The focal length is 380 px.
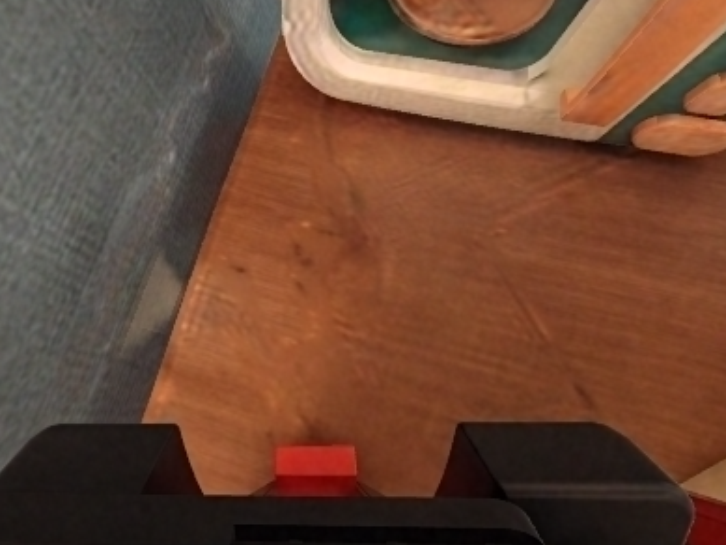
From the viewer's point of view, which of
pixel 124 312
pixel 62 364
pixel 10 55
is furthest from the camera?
pixel 124 312

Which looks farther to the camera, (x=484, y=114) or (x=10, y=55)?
(x=484, y=114)

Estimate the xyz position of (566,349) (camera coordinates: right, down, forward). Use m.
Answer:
(0.083, 0.033, 0.190)

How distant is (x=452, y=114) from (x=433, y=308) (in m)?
0.098

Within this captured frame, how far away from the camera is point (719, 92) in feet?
0.562

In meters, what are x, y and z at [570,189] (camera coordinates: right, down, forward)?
(0.096, -0.042, 0.213)

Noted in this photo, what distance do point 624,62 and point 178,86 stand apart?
0.232 m

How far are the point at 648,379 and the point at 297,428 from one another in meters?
0.150

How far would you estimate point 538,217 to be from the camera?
0.206 m

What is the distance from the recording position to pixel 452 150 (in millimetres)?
211

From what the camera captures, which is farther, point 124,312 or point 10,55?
point 124,312

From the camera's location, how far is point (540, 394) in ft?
0.600

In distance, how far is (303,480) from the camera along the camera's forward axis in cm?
13.4

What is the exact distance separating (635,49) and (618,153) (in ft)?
0.291

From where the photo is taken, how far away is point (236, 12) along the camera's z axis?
281mm

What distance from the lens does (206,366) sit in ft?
0.538

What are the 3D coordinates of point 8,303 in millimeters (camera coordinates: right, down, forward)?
(-160, 14, 138)

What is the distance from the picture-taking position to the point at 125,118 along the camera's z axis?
0.189 metres

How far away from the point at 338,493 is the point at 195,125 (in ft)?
0.803

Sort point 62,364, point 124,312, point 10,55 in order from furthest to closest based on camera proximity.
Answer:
point 124,312 → point 62,364 → point 10,55

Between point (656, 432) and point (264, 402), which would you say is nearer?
point (264, 402)

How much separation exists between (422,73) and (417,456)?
0.556 ft

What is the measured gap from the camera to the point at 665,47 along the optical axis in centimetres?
14.2
